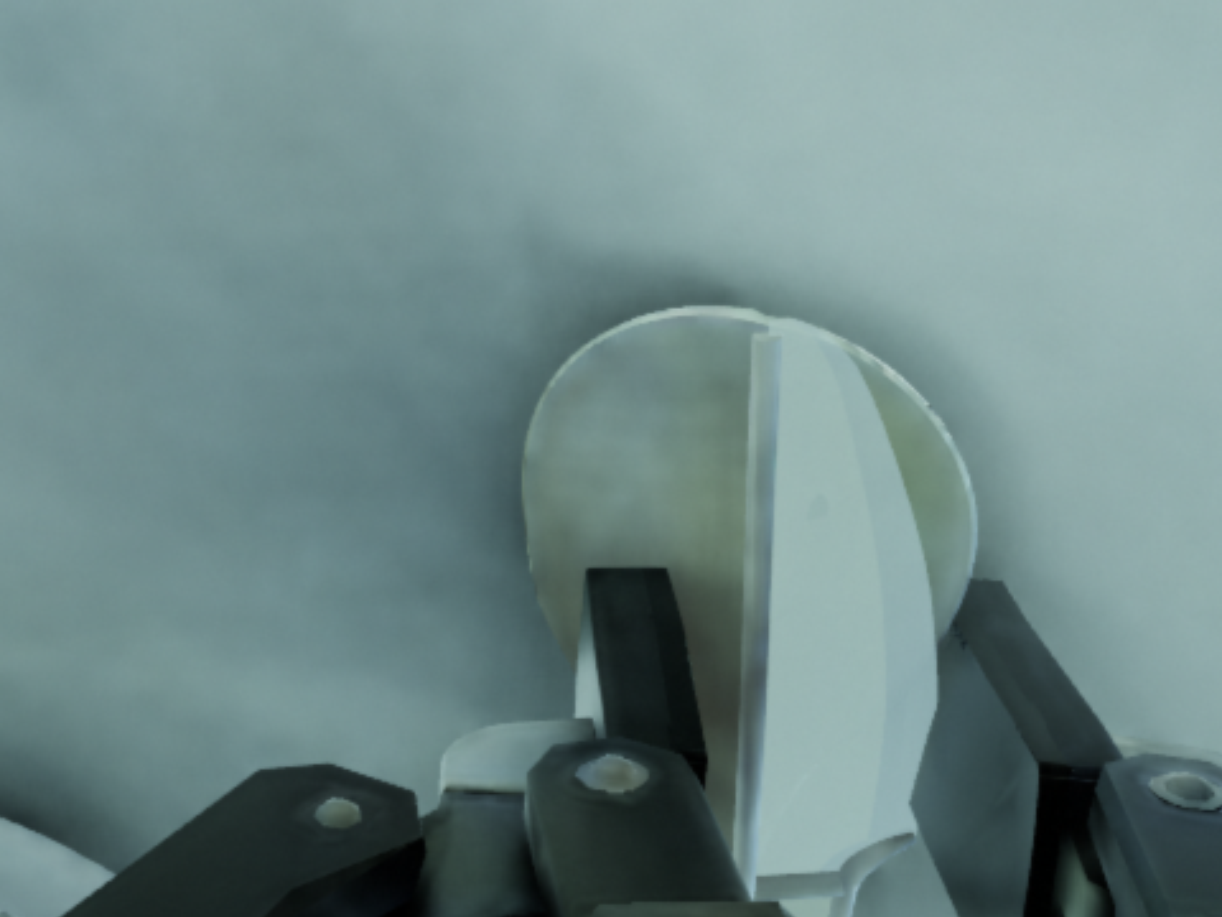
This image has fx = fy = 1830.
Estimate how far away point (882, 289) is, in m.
0.154
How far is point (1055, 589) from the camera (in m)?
0.171
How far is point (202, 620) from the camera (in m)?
0.174
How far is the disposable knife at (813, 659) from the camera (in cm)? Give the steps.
Real span ≈ 1.7 cm
Edge pixels: (741, 657), (936, 664)
Span in the image = sqrt((936 - 741)^2 + (664 - 657)^2) = 195 px
Depth = focal length * real span / span in the image = 1830 * 1.7 / 195 = 16.0 cm
